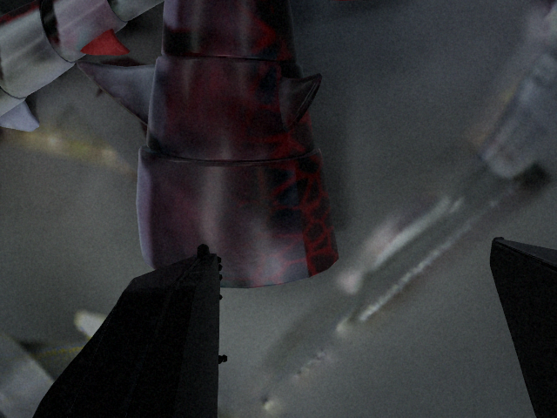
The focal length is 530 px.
fingers to point column 427, row 23 forward along the approach axis (millimetres)	78
fingers to point column 346, row 324 forward along the approach axis (millimetres)	58
end effector to point column 375, row 41 axial (millimetres)	80
point column 427, row 23 lateral offset from the gripper axis (millimetres; use signs: + is right)	30
